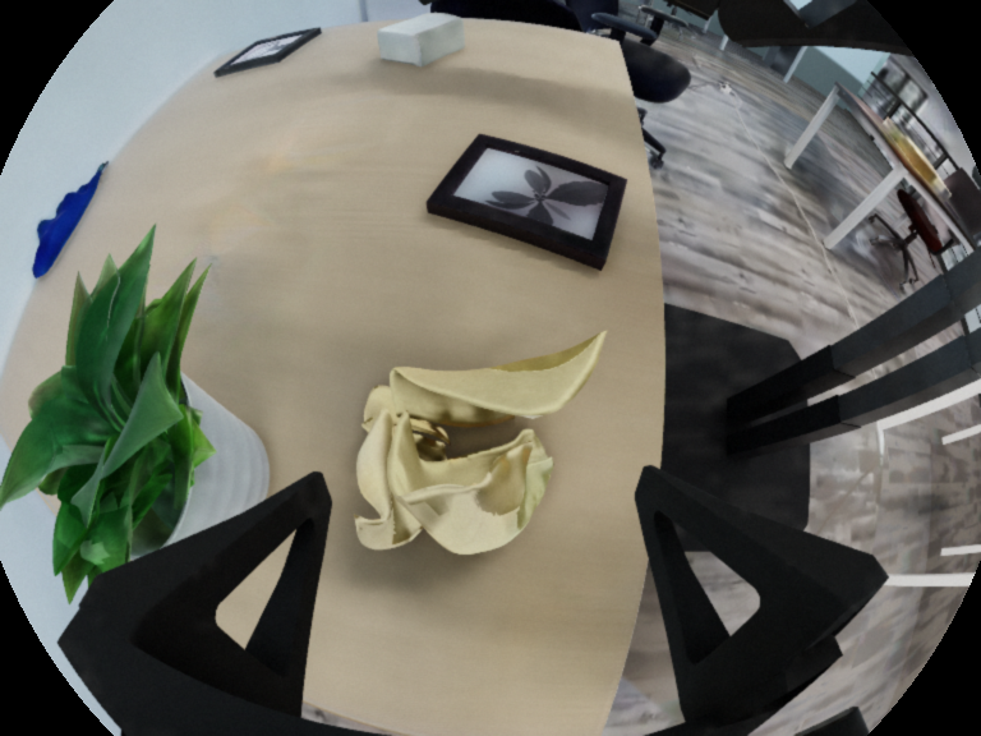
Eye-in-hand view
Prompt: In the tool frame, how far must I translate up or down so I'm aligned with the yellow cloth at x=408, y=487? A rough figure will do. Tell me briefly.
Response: Move 2in down.

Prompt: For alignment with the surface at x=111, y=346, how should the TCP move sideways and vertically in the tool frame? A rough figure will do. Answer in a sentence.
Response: Before approaching the surface at x=111, y=346, the arm must first move 6in left and 2in up.

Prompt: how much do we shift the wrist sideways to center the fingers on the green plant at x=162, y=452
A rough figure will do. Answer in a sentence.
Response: The arm's lateral step to align the jaws with the green plant at x=162, y=452 is 7in left.

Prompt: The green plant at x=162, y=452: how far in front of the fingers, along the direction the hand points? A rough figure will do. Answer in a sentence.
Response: Ignoring sideways offset, the green plant at x=162, y=452 is ahead of the fingertips along the gripper's axis by 1in.

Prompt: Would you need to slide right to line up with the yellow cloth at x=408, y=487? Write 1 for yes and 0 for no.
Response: 0

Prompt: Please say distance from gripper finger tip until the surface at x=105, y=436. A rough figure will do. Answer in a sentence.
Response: Distance from the claw tips to the surface at x=105, y=436 is estimated at 8in.

